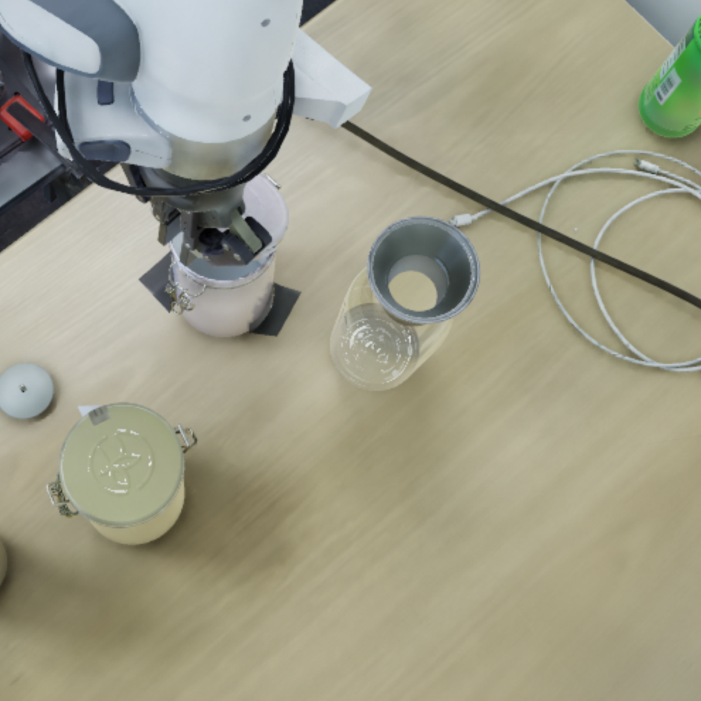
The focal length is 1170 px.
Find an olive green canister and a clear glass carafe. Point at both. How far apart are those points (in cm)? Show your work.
Olive green canister: pixel (104, 451), depth ≈ 87.1 cm
Clear glass carafe: pixel (377, 342), depth ≈ 92.0 cm
Offset in the image plane ≈ 22.1 cm
Depth offset = 92.0 − 87.1 = 4.9 cm
Straight-line distance = √(offset in the image plane² + depth offset²) = √(22.1² + 4.9²) = 22.6 cm
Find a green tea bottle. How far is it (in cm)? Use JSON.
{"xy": [676, 112], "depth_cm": 112.7}
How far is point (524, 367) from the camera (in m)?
1.09
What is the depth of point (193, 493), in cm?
103.5
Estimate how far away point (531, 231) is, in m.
1.14
